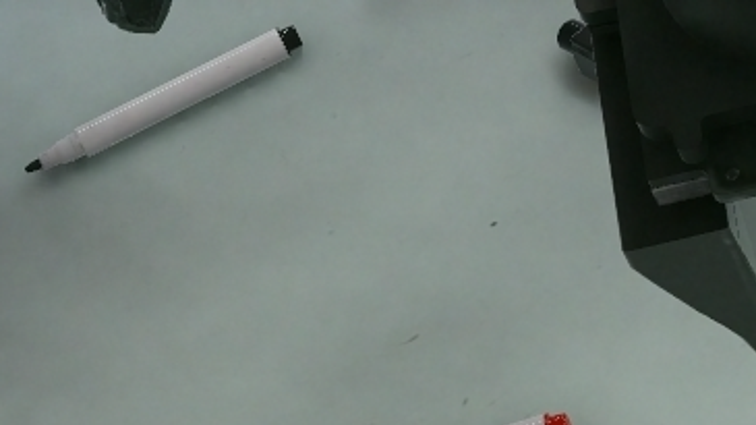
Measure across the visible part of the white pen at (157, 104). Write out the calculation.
Real size ~ 8.9 cm
Edges: (24, 171), (298, 34)
Size in the image = sqrt((298 - 24)**2 + (171 - 34)**2) = 306 px
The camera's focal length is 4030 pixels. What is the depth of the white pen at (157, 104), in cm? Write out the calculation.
Distance = focal length * real size / size in the image = 4030 * 8.9 / 306 = 117.2 cm
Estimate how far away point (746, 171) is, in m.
0.791
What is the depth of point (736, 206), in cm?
81.7
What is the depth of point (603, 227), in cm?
107.0
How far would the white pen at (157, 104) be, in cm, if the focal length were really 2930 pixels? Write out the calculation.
Distance = focal length * real size / size in the image = 2930 * 8.9 / 306 = 85.2 cm
